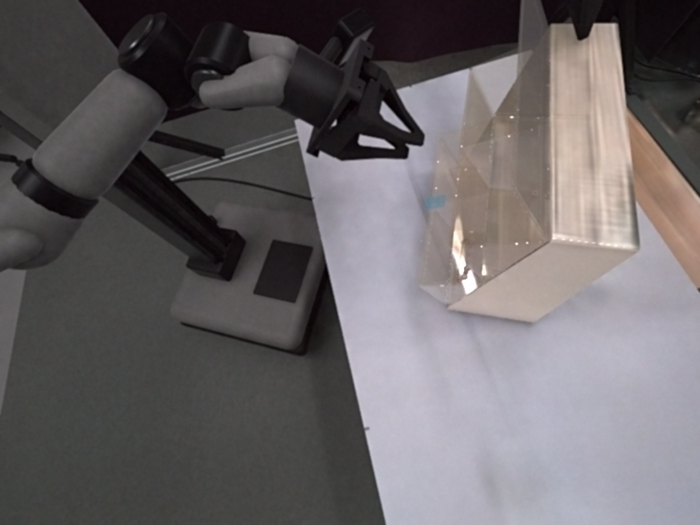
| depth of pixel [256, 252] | 118 cm |
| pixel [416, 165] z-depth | 63 cm |
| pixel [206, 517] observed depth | 107 cm |
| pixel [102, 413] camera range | 124 cm |
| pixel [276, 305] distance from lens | 110 cm |
